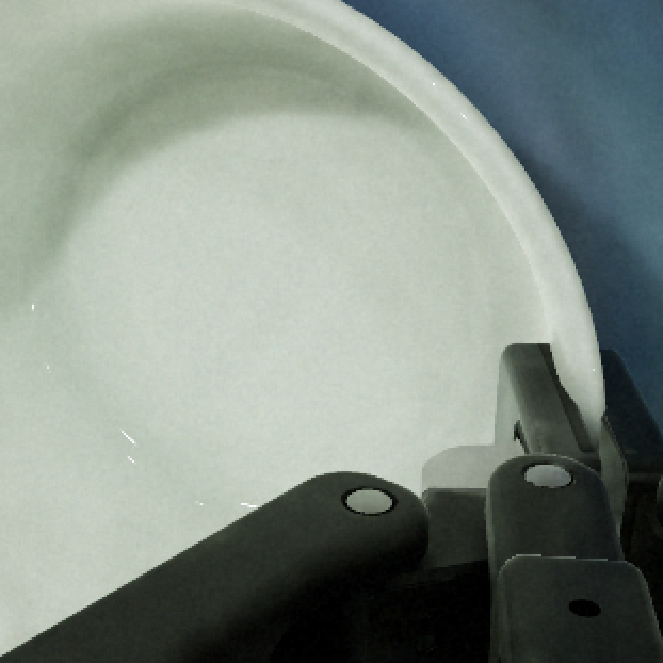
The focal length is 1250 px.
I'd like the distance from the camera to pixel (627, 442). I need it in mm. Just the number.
138
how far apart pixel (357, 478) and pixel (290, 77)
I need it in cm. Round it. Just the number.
8
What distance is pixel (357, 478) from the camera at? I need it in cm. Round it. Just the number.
12
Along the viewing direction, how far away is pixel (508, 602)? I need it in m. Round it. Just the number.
0.10
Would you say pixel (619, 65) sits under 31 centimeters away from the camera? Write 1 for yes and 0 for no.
1
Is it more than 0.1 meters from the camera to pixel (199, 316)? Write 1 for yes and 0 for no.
1
